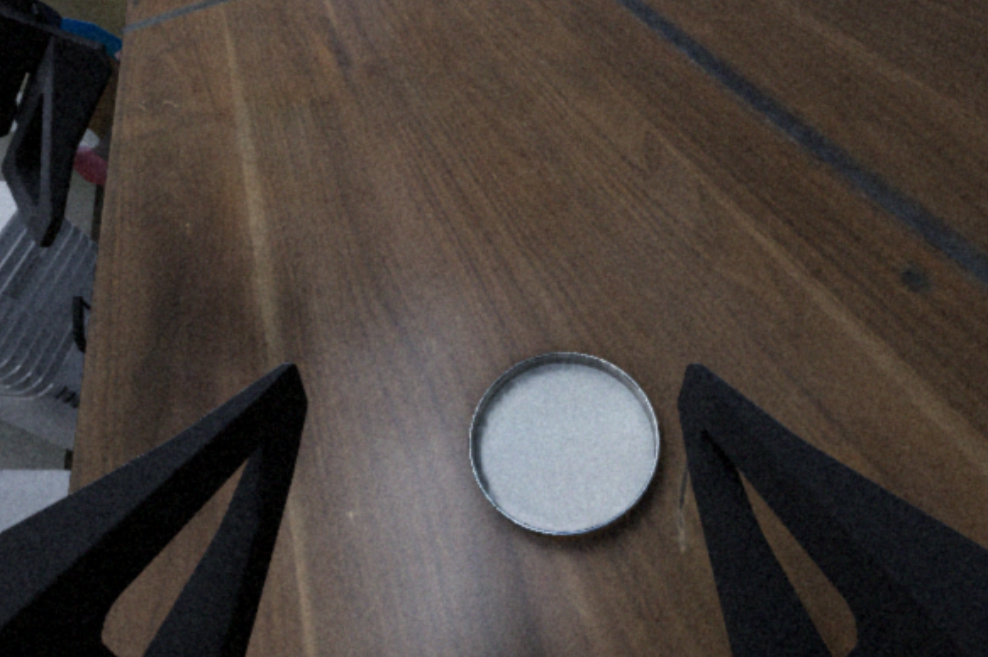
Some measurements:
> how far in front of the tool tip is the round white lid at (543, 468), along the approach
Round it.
6 cm
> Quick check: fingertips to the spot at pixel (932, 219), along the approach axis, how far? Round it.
17 cm
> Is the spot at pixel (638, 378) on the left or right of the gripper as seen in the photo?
Right
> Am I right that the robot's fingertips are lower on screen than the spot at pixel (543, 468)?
No
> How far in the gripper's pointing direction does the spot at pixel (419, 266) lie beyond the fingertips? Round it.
18 cm
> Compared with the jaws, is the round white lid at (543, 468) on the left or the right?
Right
